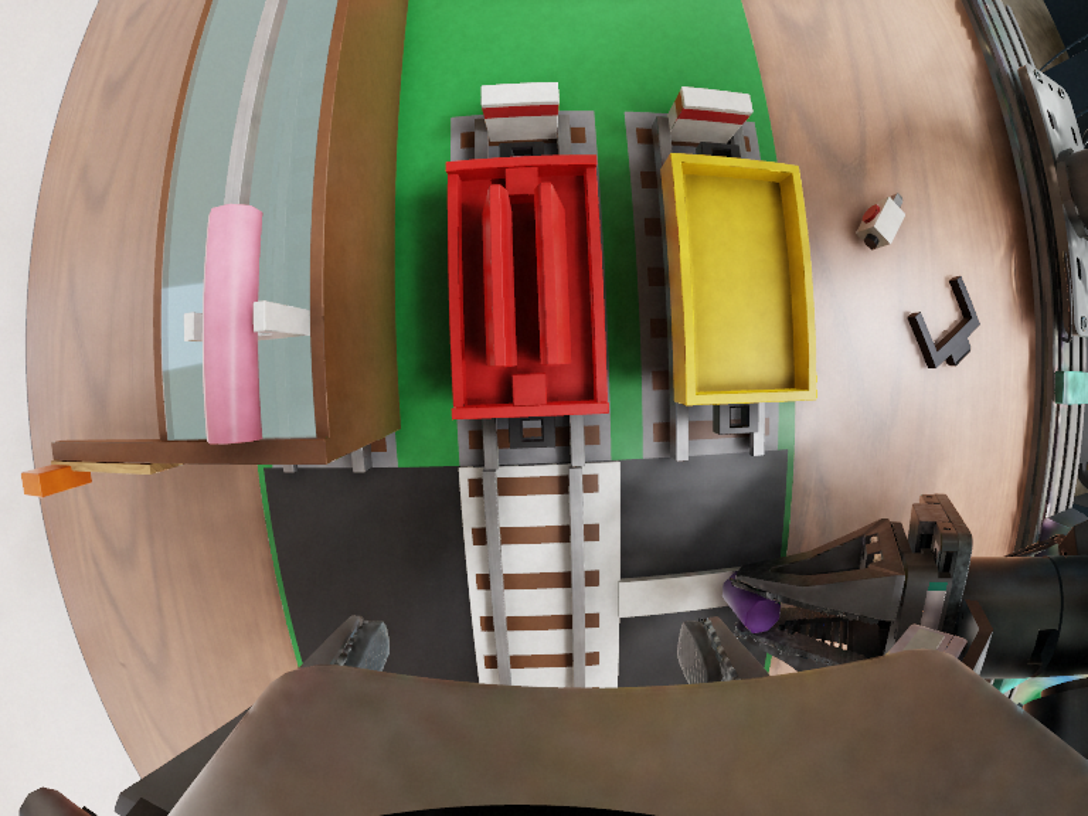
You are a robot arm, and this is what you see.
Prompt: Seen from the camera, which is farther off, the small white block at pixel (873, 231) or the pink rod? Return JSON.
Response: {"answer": "small white block"}

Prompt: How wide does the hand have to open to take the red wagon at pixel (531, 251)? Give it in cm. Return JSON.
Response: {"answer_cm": 5.6}

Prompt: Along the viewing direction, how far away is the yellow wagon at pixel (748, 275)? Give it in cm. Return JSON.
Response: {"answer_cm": 17.9}

